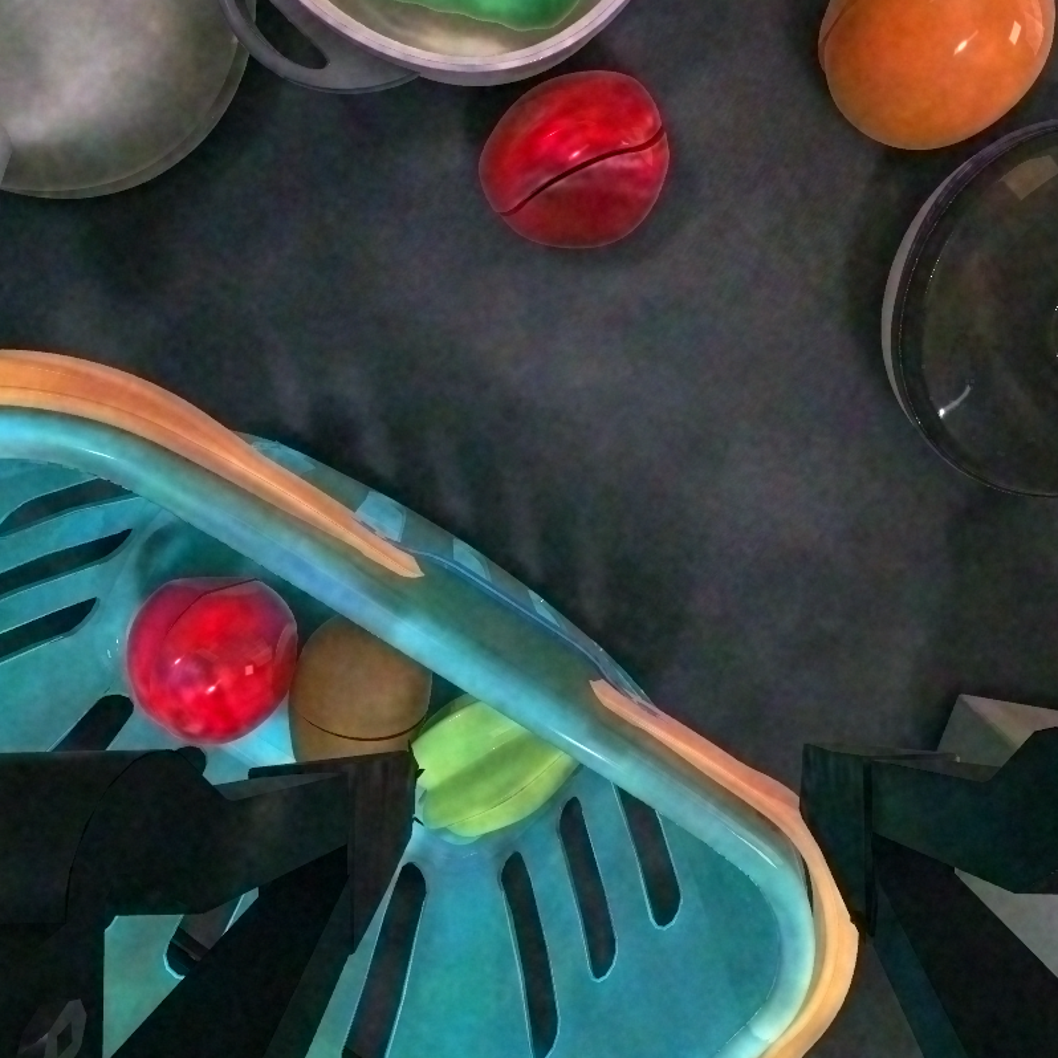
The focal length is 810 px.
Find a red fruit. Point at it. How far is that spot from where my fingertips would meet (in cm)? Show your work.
Where the fingertips would meet: at (610, 795), depth ≈ 13.5 cm
Red fruit: at (243, 652), depth ≈ 25.2 cm
Forward = object depth − fingertip depth = 25.2 − 13.5 = 11.7 cm
Right of the fingertips ≈ -11.3 cm
Down from the fingertips ≈ 0.4 cm
Straight-line distance = √(forward² + right² + down²) = √(11.7² + (-11.3)² + 0.4²) = 16.3 cm
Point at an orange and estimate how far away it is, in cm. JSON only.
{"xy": [955, 24], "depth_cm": 20.6}
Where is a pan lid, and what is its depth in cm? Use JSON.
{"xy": [1000, 336], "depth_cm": 24.5}
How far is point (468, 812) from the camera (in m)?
0.268
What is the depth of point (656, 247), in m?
0.273
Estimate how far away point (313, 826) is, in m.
0.099
